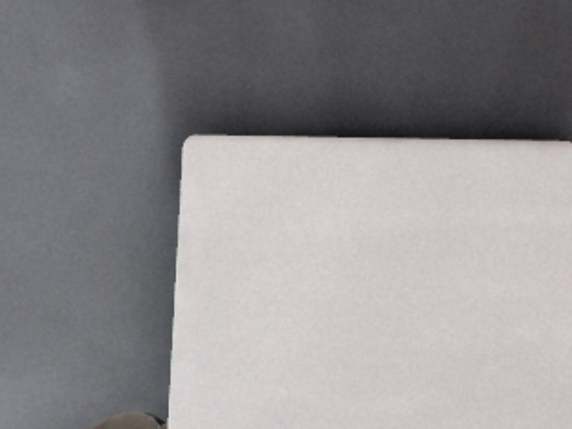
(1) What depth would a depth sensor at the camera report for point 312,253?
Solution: Along the camera's viewing axis, point 312,253 is 0.074 m out.
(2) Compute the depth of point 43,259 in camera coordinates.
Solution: In this image, the depth of point 43,259 is roughly 0.091 m.
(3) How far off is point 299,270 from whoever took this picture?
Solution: Point 299,270 appears at a camera distance of 0.073 m.
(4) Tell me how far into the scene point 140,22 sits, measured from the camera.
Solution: The depth of point 140,22 is 0.080 m.
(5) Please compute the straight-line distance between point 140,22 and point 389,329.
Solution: Taking depth into account, point 140,22 and point 389,329 are 0.021 m apart.
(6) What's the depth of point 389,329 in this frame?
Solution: The camera sees point 389,329 at a depth of 0.071 m.
